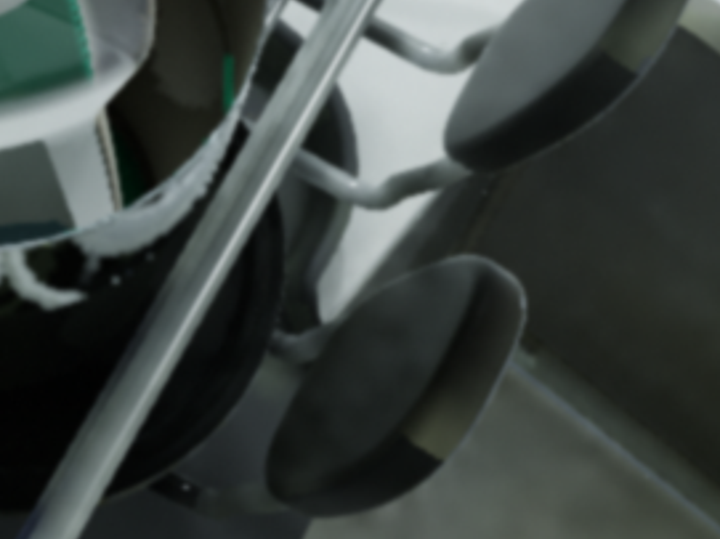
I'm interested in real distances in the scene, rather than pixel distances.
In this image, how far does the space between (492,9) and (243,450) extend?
115 millimetres

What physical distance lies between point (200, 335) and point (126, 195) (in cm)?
2.7

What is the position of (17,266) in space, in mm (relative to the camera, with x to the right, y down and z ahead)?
(-38, 0, 198)

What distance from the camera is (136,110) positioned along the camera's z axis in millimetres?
286

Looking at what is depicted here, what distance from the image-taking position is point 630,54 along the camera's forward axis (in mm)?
238

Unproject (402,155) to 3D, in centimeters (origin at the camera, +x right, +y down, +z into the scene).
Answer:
(0.9, -2.4, 37.9)

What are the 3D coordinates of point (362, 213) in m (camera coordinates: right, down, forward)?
(0.001, -0.012, 0.373)

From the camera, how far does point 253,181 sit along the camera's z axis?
235 millimetres

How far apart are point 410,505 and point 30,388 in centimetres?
32.6

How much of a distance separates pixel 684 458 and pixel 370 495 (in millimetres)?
401

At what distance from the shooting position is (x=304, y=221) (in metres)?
0.363

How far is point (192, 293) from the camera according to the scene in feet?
0.751

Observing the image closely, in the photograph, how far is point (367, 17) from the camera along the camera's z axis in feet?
0.807

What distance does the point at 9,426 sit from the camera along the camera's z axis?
283mm

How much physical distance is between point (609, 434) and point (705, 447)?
0.036 meters

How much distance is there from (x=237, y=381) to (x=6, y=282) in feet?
0.301

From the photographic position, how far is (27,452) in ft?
0.928

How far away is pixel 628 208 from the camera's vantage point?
1.659 feet
